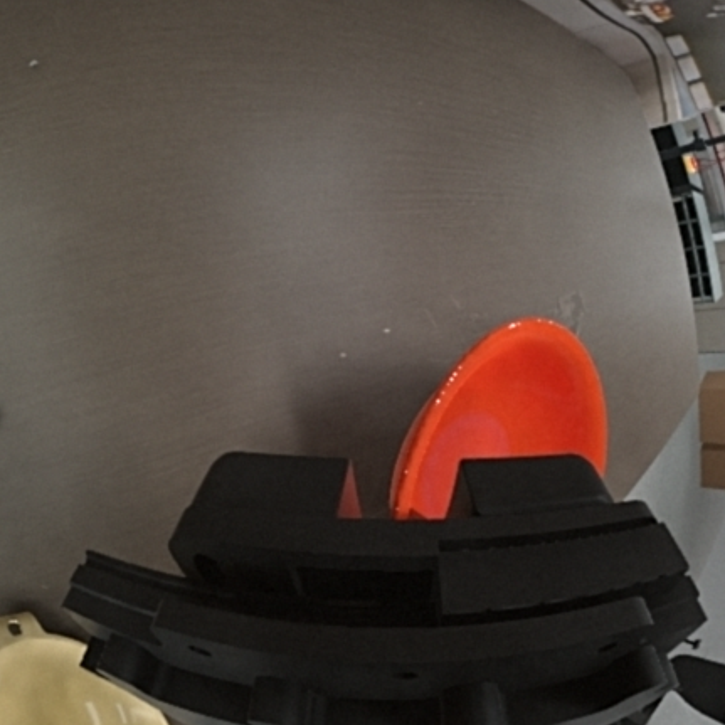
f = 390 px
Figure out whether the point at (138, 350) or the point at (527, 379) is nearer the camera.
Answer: the point at (138, 350)
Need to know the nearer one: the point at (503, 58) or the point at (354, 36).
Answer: the point at (354, 36)
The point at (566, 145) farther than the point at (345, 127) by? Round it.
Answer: 13 centimeters
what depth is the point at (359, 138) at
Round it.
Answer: 22 centimeters
